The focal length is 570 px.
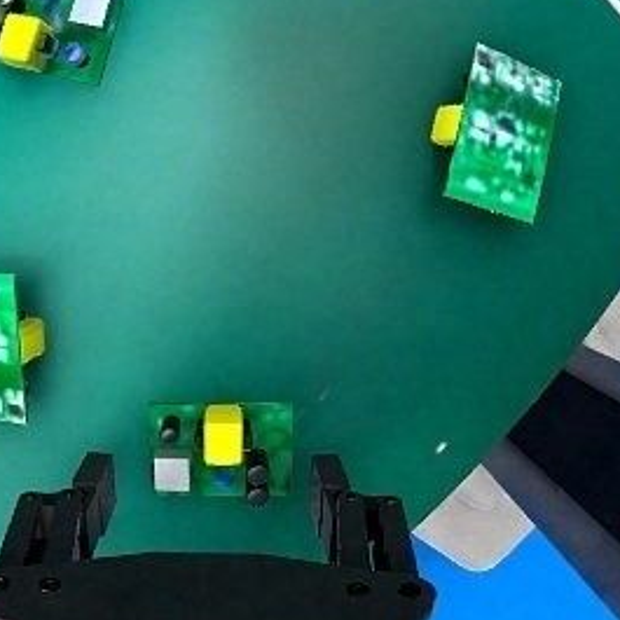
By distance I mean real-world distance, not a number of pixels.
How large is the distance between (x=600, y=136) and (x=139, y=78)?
16.5 cm

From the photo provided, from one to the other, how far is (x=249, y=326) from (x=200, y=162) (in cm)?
5.4

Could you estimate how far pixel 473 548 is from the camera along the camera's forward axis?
827 millimetres

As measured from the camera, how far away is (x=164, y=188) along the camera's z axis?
168mm

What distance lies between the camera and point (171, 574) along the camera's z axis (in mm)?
107

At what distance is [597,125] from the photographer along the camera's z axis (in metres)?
0.18

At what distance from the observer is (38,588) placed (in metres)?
0.10

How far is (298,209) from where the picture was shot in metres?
0.18

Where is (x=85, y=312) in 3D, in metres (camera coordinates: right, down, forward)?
(-0.072, 0.002, 0.174)

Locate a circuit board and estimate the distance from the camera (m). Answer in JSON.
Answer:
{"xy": [221, 445], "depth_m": 0.171}

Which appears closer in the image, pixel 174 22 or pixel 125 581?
pixel 125 581

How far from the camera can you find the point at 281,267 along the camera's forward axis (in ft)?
0.59

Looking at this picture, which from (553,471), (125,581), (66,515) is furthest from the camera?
(553,471)

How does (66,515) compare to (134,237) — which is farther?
(134,237)

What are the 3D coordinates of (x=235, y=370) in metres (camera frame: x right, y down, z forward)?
(-0.024, 0.020, 0.185)

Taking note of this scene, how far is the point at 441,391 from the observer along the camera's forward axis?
0.20 m

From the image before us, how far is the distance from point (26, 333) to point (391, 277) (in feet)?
0.38

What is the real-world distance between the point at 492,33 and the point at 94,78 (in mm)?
134
